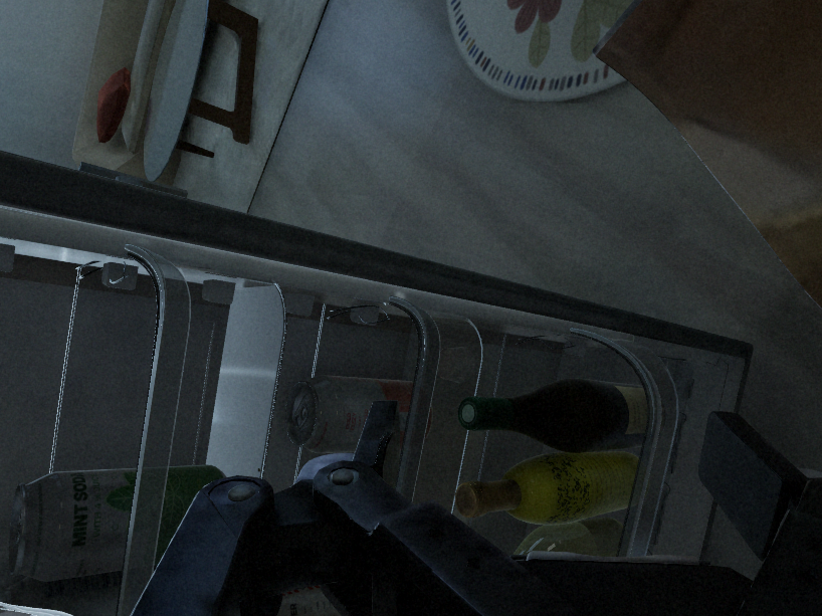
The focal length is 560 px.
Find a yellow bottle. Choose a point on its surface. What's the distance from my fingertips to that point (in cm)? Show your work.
Where the fingertips would meet: pixel (544, 420), depth ≈ 17.0 cm
Yellow bottle: pixel (550, 494), depth ≈ 50.6 cm
Ahead = object depth - fingertip depth = 50.6 - 17.0 = 33.6 cm
Right of the fingertips ≈ 6.1 cm
Down from the fingertips ≈ 10.6 cm
Total distance = sqrt(ahead^2 + right^2 + down^2) = sqrt(33.6^2 + 6.1^2 + 10.6^2) = 35.8 cm
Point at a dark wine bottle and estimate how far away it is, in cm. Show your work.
Location: (605, 425)
Edge pixels: (552, 382), (552, 448)
Span in pixels = 448 - 382 = 66 px
Real span ≈ 6.2 cm
Distance = focal length * real span / span in pixels = 560 * 6.2 / 66 = 52.6 cm
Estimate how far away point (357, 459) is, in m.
0.124
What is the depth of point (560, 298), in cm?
64.6
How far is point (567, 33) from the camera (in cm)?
159.8
